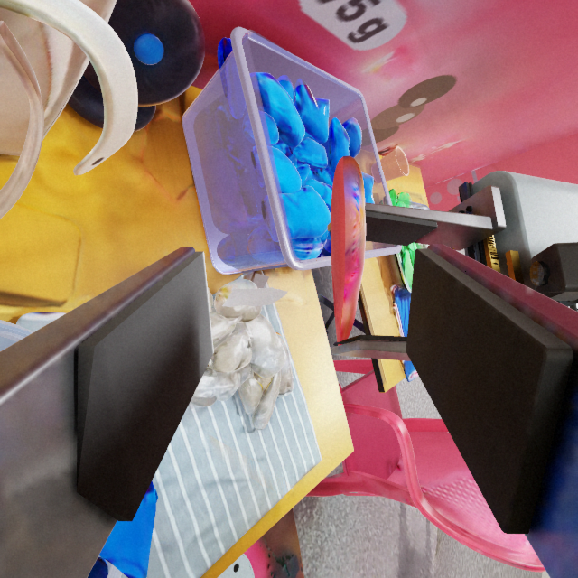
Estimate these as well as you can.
the small bag at (271, 397) z-depth - 0.476 metres.
distance the red pouch at (352, 232) to the clear plastic bin at (244, 218) - 0.293 metres.
farther of the red pouch at (352, 232) and the spot at (521, 177) - The spot at (521, 177).
the spot at (110, 4) / the small bag at (271, 397) distance - 0.410 metres.
measured depth of the spot at (368, 223) - 0.193 metres.
